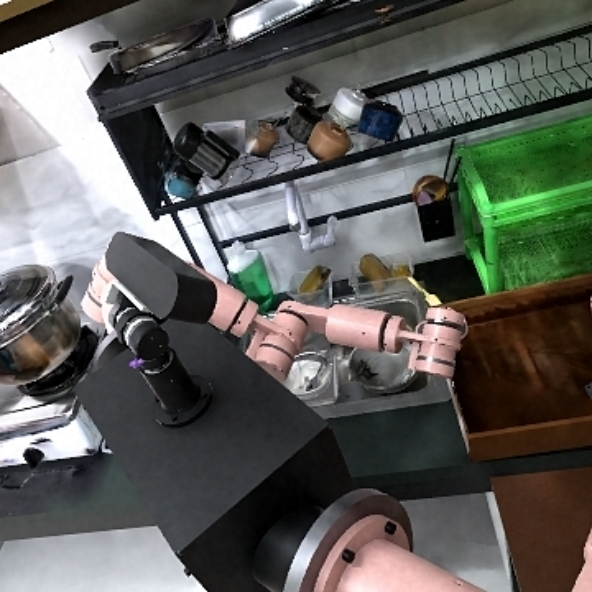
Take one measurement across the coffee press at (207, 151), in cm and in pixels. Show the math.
Actual size ≈ 13.5 cm
Edges: (178, 131), (235, 171)
Apparent size = √((235 − 178)² + (171 − 131)²) = 70 px
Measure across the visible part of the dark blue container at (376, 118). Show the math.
Actual size ≈ 7.6 cm
Edges: (360, 113), (399, 126)
Apparent size = √((399 − 360)² + (126 − 113)²) = 41 px
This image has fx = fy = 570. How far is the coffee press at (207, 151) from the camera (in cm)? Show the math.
Distance = focal length × actual size ÷ apparent size = 570 × 13.5 ÷ 70 = 109.9 cm
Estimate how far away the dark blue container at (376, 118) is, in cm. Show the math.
Distance = focal length × actual size ÷ apparent size = 570 × 7.6 ÷ 41 = 105.7 cm
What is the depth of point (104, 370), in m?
0.702
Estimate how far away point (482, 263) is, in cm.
131.9
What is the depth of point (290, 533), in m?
0.522
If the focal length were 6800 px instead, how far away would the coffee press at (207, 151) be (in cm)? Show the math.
Distance = focal length × actual size ÷ apparent size = 6800 × 13.5 ÷ 70 = 1311.4 cm
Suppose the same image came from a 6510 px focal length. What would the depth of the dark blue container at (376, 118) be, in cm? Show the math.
Distance = focal length × actual size ÷ apparent size = 6510 × 7.6 ÷ 41 = 1206.7 cm
